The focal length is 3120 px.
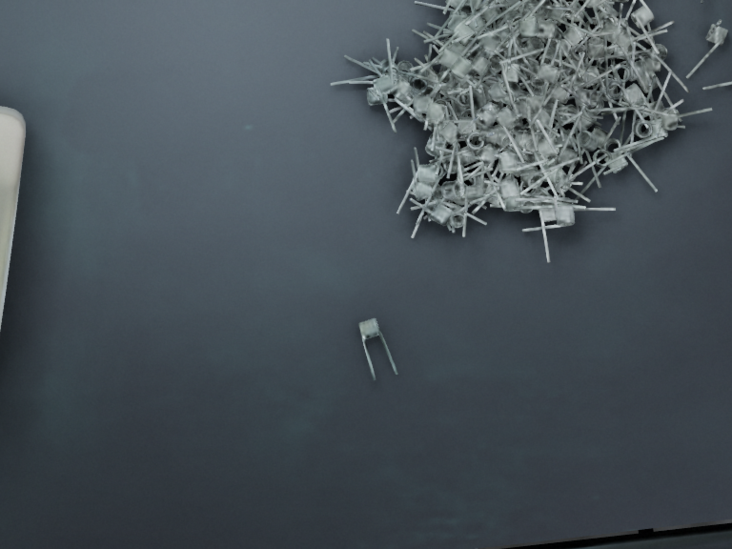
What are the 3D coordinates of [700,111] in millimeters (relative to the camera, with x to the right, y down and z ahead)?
(85, -42, 797)

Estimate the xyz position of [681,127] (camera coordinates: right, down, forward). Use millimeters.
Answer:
(81, -38, 804)

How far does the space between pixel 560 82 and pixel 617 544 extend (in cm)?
11.9

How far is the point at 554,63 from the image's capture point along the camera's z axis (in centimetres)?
80.1

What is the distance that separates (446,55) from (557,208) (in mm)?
48

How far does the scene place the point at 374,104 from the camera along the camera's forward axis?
0.804 metres

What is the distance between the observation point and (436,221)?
2.620 ft

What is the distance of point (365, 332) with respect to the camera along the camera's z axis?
79.8cm

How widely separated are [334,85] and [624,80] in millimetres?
75

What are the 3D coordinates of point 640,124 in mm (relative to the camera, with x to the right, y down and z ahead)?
(70, -38, 798)

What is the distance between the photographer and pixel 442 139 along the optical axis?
0.799 m

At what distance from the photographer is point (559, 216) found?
792 mm

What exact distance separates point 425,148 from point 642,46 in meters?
0.062

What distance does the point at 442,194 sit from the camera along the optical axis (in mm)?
796

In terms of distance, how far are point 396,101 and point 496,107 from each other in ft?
0.086

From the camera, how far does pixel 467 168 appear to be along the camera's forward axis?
2.615 ft

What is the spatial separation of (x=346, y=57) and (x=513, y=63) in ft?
0.142

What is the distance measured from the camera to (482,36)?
796 millimetres
